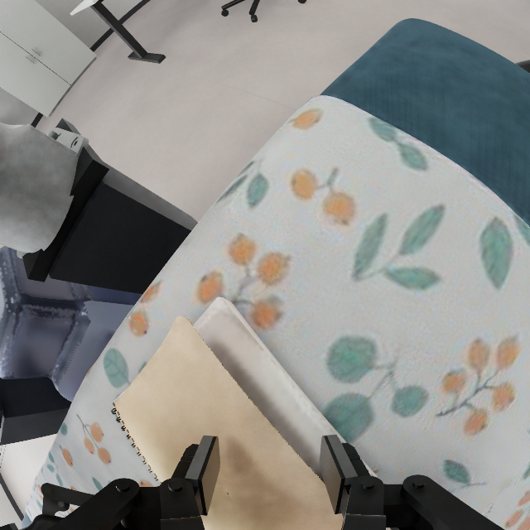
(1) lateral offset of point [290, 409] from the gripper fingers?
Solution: right by 1.2 cm
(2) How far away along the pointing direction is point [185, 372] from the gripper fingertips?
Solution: about 3.3 cm
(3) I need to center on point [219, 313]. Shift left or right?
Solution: left
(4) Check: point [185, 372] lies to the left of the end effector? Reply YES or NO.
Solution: YES
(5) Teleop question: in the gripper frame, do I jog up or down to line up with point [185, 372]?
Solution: up
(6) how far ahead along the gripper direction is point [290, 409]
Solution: about 3.6 cm
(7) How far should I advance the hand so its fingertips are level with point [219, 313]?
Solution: about 5.4 cm
